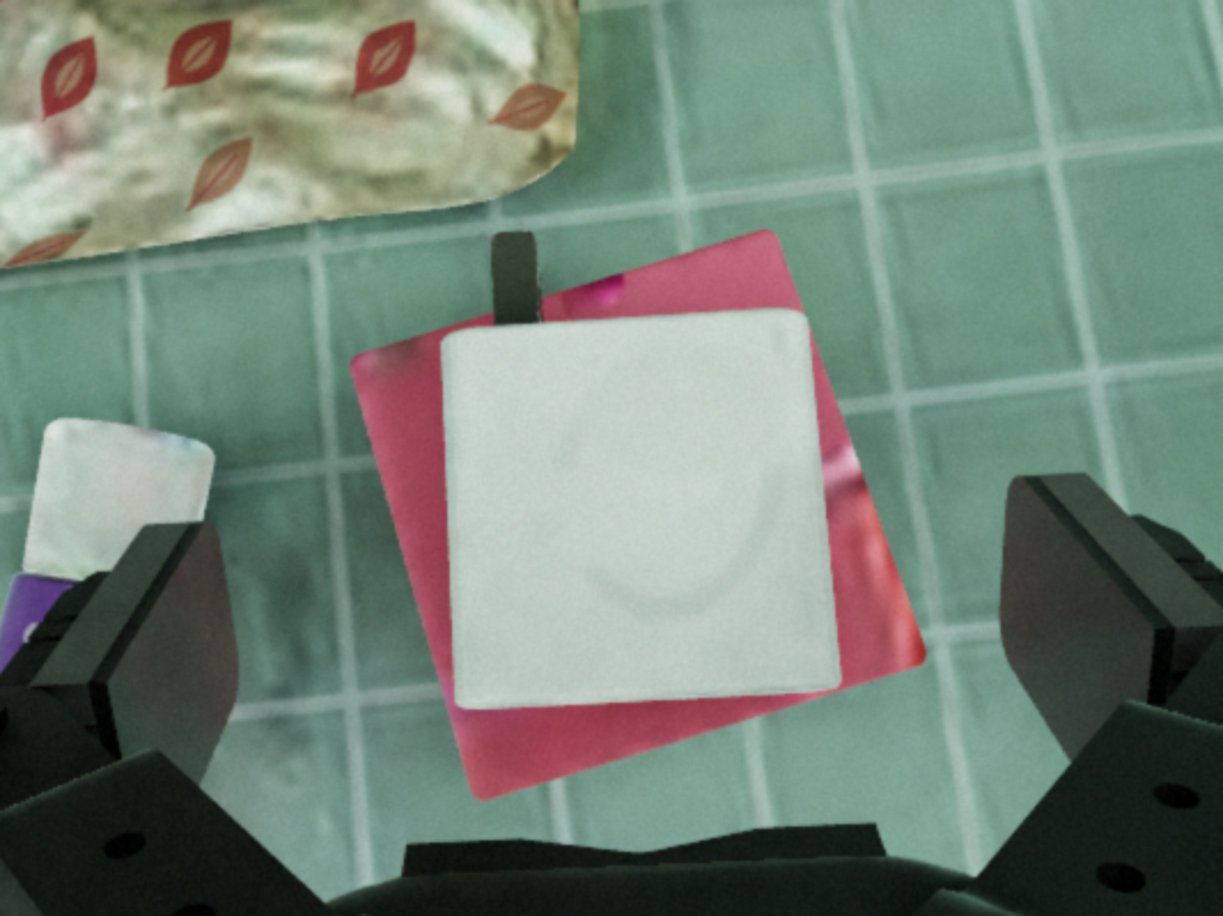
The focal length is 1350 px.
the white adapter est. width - 1.9 inches
